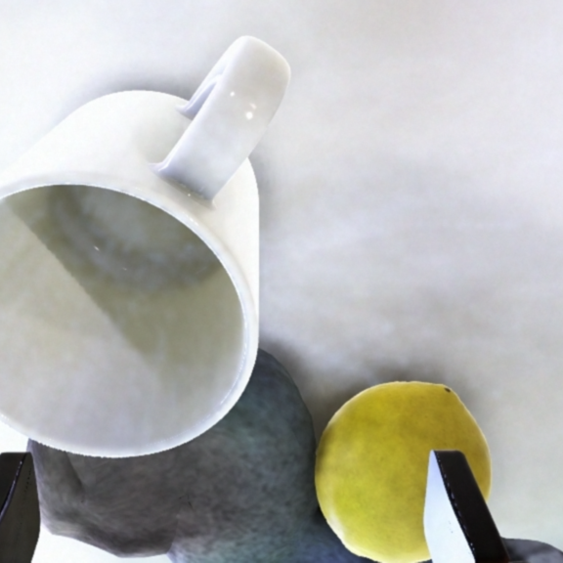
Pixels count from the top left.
The remaining forward travel before the fingers are even with the white mug @ column 84, row 306 is 4.4 in.
In the tool frame, the surface at column 469, row 136 is offset from the fingertips by 3.3 in right, 1.8 in up and 5.2 in forward.
The lateral offset of the white mug @ column 84, row 306 from the gripper fingertips is 2.2 in left.
